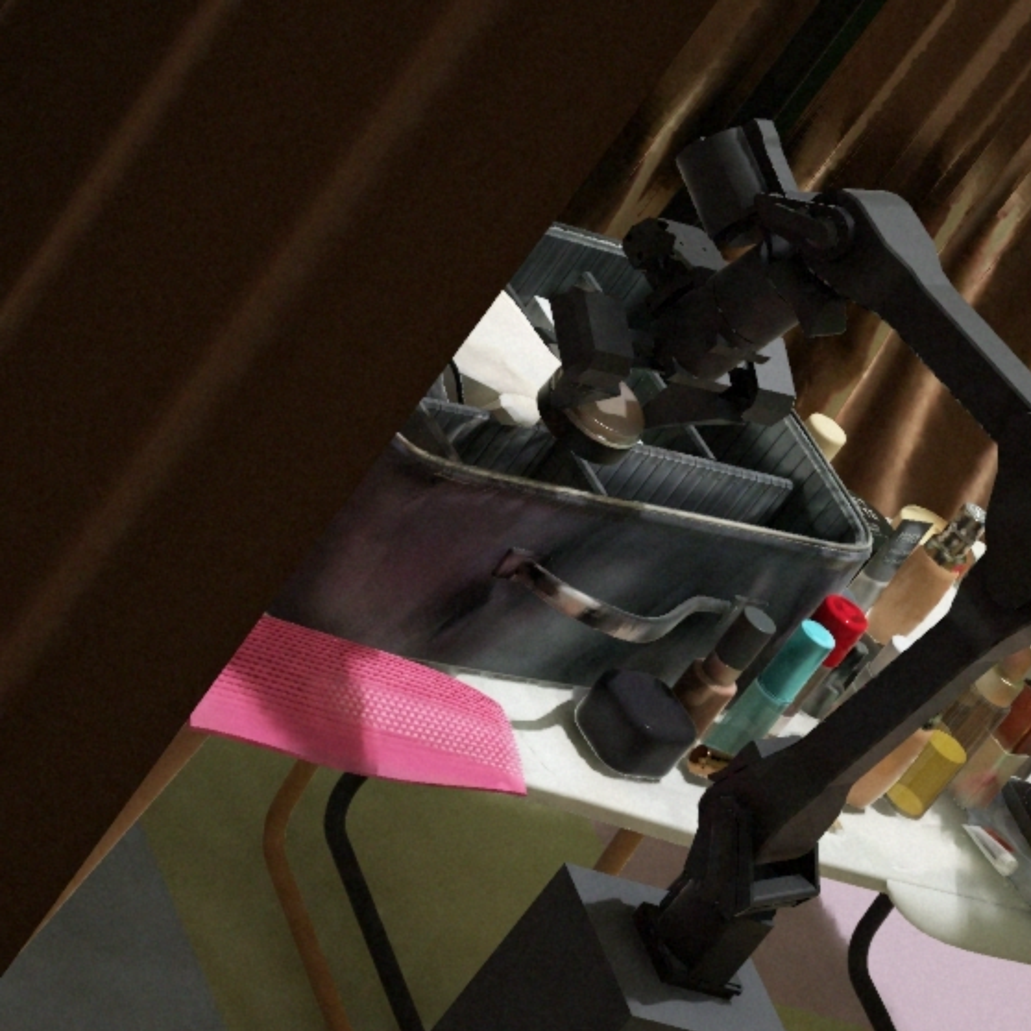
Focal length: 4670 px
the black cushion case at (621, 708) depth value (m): 3.2
